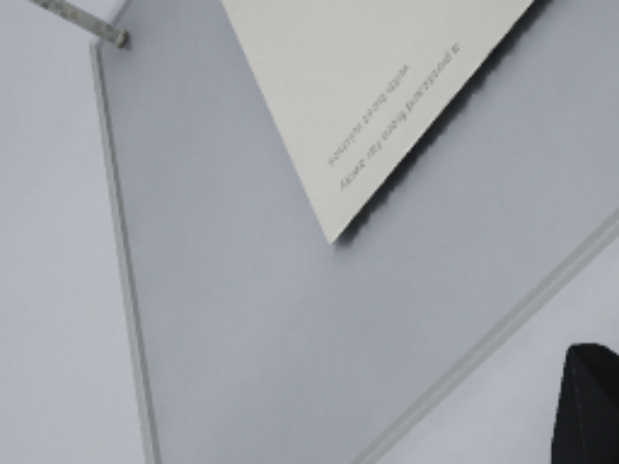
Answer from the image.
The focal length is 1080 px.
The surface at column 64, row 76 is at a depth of 44.5 cm.
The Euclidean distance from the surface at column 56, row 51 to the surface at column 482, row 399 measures 32.3 cm.
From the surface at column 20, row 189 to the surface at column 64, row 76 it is 5.0 cm.
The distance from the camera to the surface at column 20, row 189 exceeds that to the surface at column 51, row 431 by 10.5 cm.
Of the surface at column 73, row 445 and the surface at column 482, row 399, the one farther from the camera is the surface at column 73, row 445.
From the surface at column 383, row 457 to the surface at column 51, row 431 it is 15.6 cm.
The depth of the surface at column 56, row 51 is 46.4 cm.
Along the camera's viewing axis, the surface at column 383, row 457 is 20.9 cm out.
